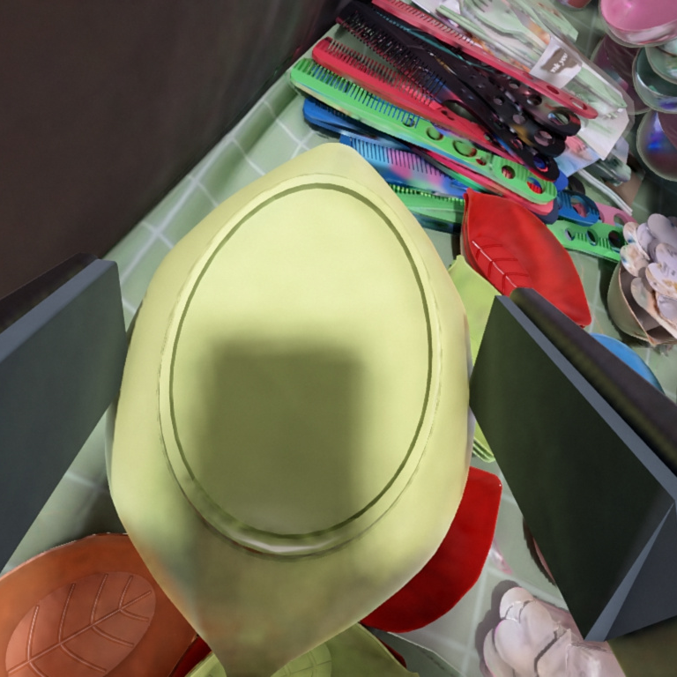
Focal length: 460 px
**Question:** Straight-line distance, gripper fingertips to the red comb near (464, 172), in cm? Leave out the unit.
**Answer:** 29.6

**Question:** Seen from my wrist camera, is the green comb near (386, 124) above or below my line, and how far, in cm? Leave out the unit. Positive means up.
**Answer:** 1.6

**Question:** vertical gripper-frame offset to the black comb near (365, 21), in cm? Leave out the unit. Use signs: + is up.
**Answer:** 8.1

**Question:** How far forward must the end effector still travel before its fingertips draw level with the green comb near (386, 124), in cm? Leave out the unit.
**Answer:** 27.9

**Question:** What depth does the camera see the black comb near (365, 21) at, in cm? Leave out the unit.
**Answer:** 33.6

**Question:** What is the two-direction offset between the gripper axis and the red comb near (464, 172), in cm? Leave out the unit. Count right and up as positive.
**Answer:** 10.8, -1.5

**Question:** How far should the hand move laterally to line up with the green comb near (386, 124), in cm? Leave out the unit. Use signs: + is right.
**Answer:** 5.1

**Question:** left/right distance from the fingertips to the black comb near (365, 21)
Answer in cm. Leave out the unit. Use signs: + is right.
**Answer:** 3.8

